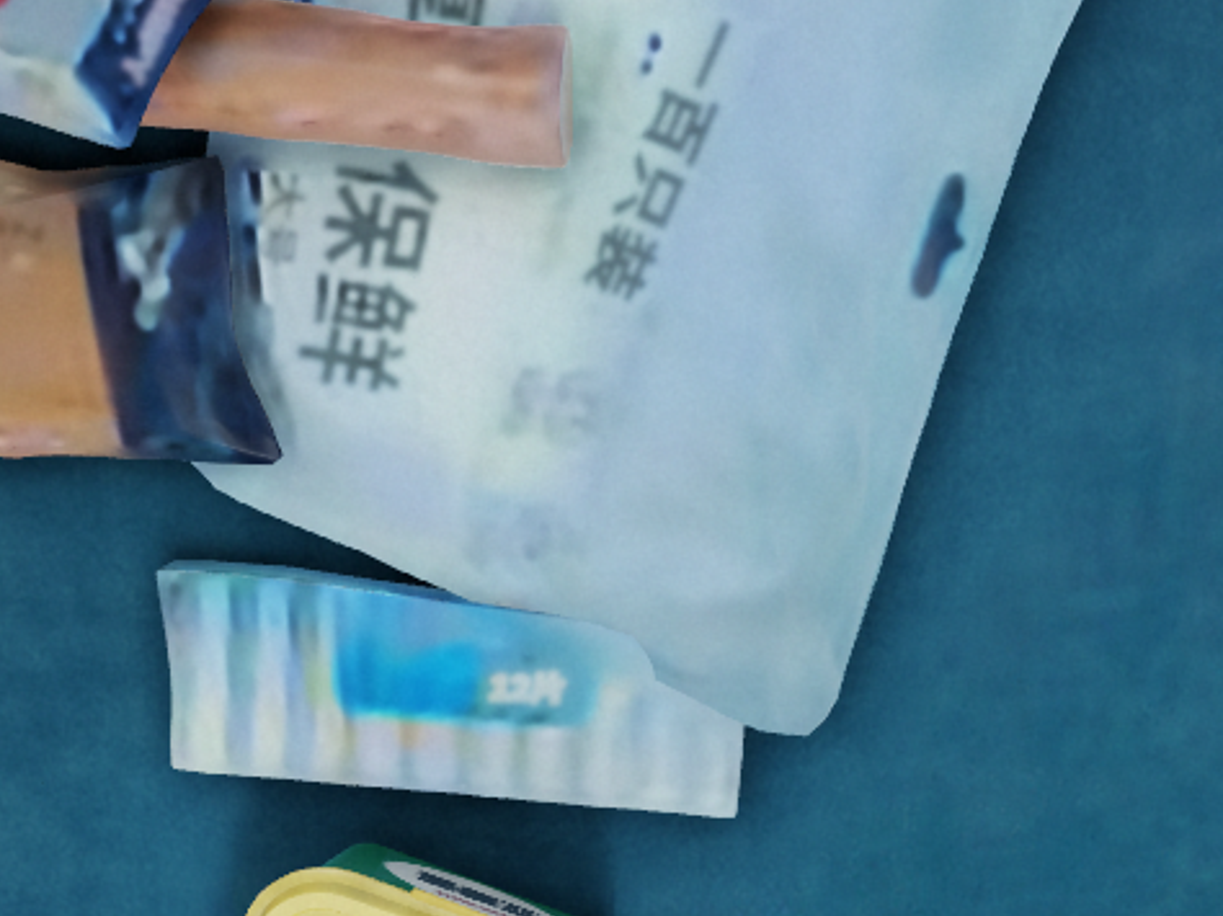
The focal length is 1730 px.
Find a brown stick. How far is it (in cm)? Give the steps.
Location: (292, 45)
Edges: (355, 144), (367, 13)
Size in pixels = √((367 - 355)² + (144 - 13)²) = 132 px
Physical size ≈ 2.7 cm
Depth = focal length · physical size / size in pixels = 1730 · 2.7 / 132 = 35.4 cm
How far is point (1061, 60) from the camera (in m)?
0.41
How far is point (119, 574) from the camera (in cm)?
43.1
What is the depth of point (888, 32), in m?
0.38
